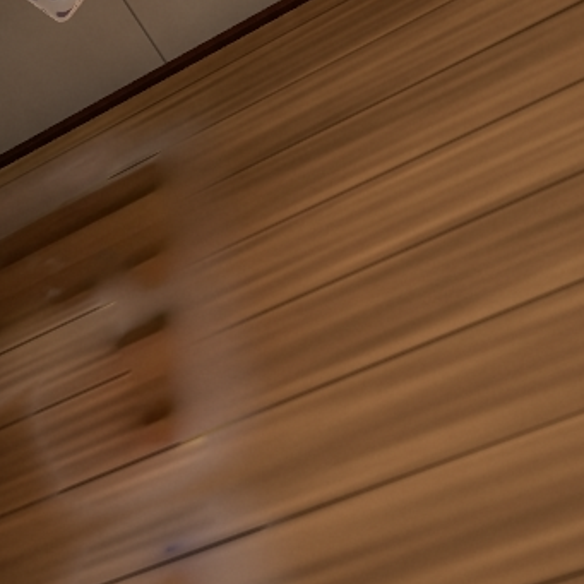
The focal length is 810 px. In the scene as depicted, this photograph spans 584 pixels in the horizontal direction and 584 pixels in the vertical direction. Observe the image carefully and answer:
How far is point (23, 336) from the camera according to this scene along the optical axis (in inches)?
34.40

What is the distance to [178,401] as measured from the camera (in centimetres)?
73.7

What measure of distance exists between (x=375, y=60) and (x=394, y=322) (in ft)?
1.13

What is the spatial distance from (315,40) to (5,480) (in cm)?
60.6

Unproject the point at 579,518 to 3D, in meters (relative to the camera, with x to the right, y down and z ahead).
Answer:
(0.183, 0.146, 0.556)

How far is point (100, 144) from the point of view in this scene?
1.03 metres

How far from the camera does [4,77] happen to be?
101.1cm

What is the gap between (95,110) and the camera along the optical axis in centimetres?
106.1

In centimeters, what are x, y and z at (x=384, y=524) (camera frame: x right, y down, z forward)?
(6.4, 16.7, 60.1)

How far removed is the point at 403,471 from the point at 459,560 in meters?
0.08

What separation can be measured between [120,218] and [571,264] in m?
0.49

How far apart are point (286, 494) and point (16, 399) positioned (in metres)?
0.34

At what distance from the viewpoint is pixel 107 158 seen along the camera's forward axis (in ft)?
3.29

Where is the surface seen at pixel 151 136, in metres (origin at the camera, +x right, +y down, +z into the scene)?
(-0.177, -0.195, 0.990)

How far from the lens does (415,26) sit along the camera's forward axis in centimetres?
90.4

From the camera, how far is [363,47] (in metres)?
0.92

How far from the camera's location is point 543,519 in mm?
563
